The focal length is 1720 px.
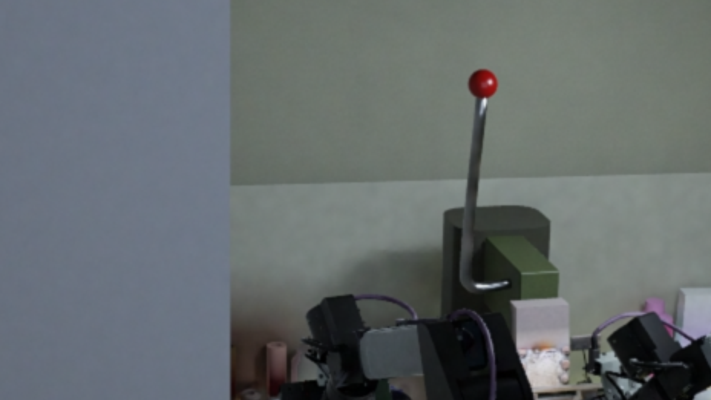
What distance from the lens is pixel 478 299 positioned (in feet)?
8.38

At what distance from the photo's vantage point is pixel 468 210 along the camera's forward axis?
2.34m

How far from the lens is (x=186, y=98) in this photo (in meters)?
1.62

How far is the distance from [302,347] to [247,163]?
31.7 cm

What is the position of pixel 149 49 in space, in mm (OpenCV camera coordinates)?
(-190, -139, 1603)

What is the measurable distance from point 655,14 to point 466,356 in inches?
46.17

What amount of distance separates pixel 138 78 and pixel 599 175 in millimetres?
1391

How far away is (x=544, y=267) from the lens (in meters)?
2.39

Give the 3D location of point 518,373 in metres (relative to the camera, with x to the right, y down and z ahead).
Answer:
(0.167, 0.178, 1.759)

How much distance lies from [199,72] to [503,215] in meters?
1.07

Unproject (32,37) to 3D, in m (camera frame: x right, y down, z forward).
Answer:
(-0.291, -0.147, 1.579)

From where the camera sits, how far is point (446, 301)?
102.76 inches

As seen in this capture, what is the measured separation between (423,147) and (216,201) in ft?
3.83

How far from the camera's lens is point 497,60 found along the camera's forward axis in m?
2.77

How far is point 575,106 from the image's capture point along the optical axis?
9.244ft

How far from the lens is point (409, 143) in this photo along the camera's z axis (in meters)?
2.79

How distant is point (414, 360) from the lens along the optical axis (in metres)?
1.84
